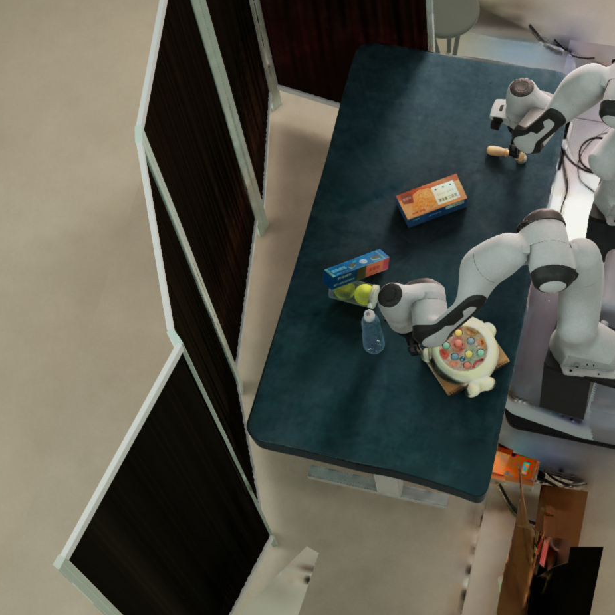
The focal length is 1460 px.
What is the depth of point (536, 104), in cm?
416.7
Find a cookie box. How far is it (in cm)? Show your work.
Position in the image: (336, 272)
Endpoints: (322, 281), (389, 256)
Span in the image = sqrt((389 - 322)^2 + (281 - 256)^2) = 72 px
Real span ≈ 22.4 cm
Distance = focal length * real span / span in the image = 1460 * 22.4 / 72 = 454.2 cm
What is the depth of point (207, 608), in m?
4.342
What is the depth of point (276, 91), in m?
5.529
